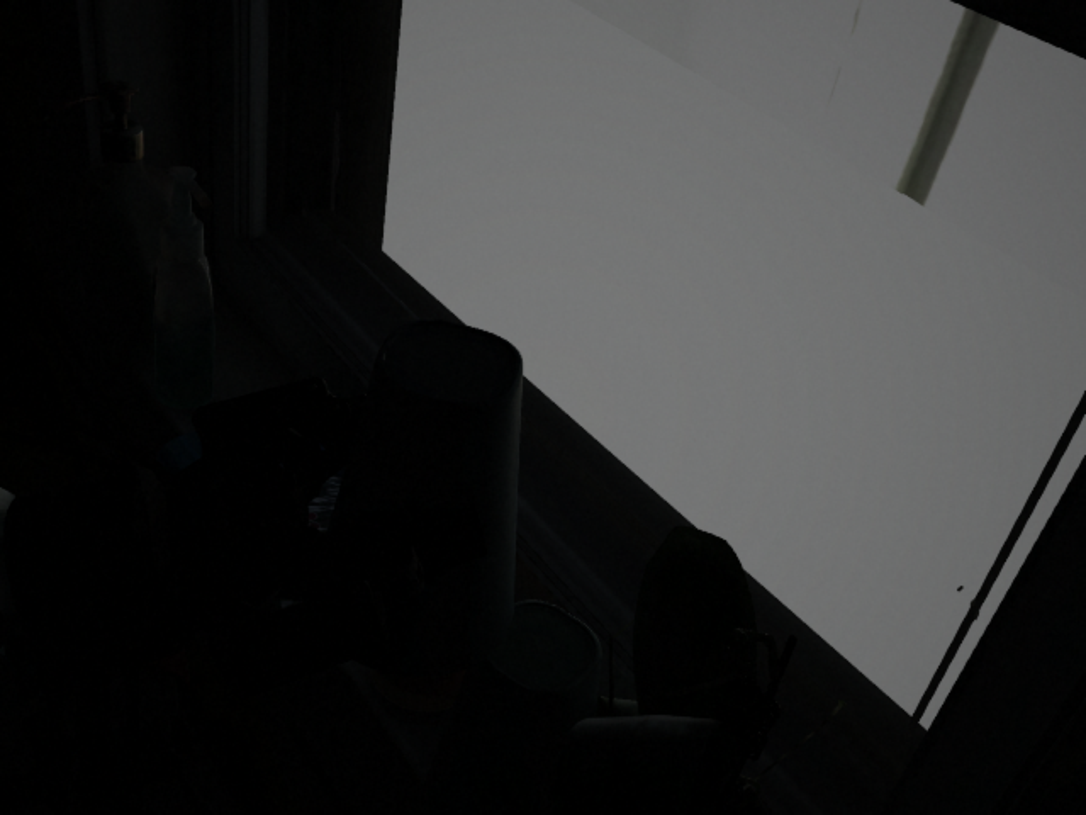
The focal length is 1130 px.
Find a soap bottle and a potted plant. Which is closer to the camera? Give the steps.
Soap bottle: at (177, 355), depth: about 79.0 cm
Potted plant: at (699, 700), depth: about 49.0 cm
Compare the depths: 49.0 < 79.0
Closer to the camera: potted plant
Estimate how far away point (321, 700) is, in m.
0.73
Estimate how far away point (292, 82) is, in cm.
89.3
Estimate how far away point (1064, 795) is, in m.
0.30
